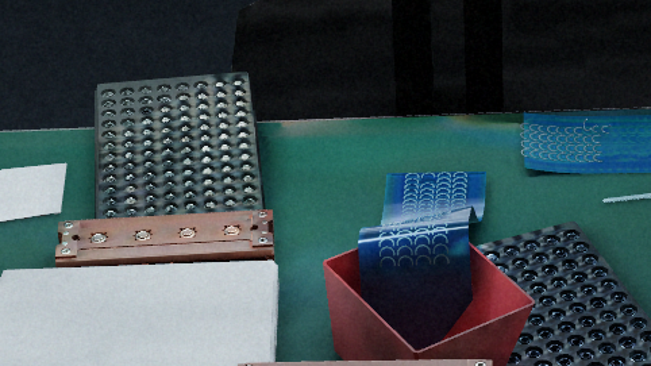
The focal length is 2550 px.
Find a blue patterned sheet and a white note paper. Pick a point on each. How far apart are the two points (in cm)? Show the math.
Blue patterned sheet: pixel (412, 265), depth ~ 214.2 cm
White note paper: pixel (41, 181), depth ~ 241.7 cm
Gap in the image plane ~ 35.9 cm
Depth gap = 241.7 - 214.2 = 27.5 cm
Straight-line distance = sqrt(gap in the image plane**2 + depth gap**2) = sqrt(35.9**2 + 27.5**2) = 45.2 cm
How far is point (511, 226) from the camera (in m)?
2.339
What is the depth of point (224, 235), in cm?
228.8
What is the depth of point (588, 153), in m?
2.433
